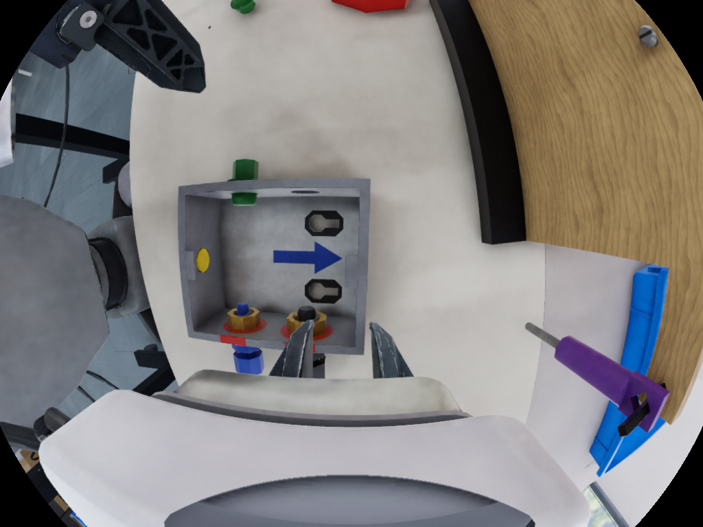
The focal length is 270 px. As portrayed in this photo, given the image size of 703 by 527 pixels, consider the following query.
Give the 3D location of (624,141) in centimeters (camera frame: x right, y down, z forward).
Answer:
(13.1, -5.9, 7.0)

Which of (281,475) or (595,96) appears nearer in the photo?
(281,475)

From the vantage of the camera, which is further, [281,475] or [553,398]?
[553,398]

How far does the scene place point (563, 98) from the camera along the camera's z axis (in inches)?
4.02

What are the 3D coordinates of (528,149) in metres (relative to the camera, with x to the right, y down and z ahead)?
(0.132, -0.085, 0.156)

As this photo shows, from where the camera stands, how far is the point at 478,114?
170 mm

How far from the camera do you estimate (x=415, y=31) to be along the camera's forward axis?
0.18 metres

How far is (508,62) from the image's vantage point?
5.55 inches

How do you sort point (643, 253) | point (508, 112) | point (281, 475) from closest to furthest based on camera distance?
point (281, 475) < point (643, 253) < point (508, 112)

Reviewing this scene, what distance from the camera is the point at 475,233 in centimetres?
20.5

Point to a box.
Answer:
(280, 240)

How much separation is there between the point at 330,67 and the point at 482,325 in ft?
0.87

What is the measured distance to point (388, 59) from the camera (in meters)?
0.18

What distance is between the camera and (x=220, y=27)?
0.580 feet

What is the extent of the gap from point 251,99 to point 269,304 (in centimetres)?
18.0

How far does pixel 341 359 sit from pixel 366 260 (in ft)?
0.38

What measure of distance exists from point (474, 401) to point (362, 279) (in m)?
0.19

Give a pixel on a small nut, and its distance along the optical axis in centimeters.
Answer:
(248, 320), 17.7 centimeters

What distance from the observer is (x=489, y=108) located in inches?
6.62
